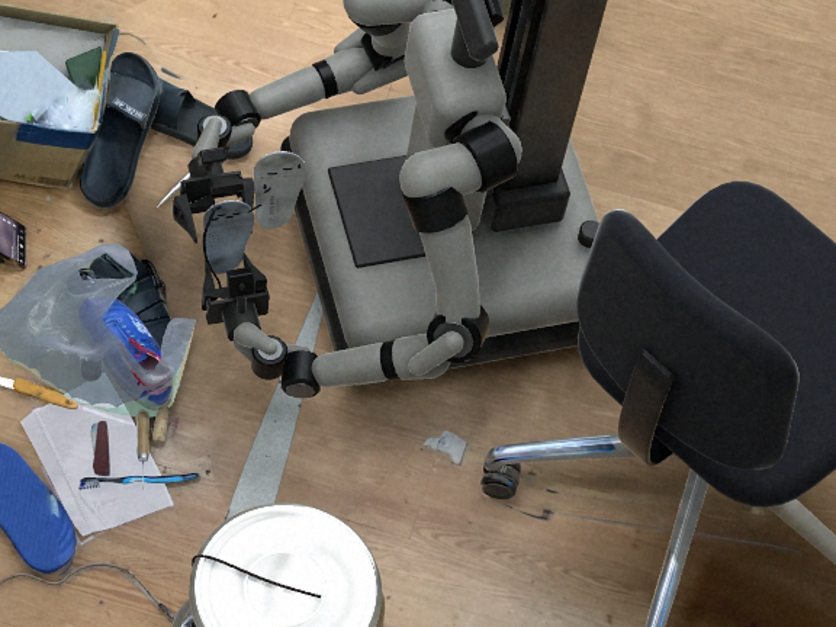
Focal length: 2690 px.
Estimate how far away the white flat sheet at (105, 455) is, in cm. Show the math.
Actual size ≈ 16.1 cm
Edges: (52, 482), (137, 440)
Apparent size = √((137 - 52)² + (482 - 440)²) = 95 px
Depth = focal length × actual size / apparent size = 2690 × 16.1 / 95 = 455.9 cm
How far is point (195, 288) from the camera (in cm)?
462.9
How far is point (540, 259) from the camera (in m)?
4.48
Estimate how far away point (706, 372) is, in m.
3.64
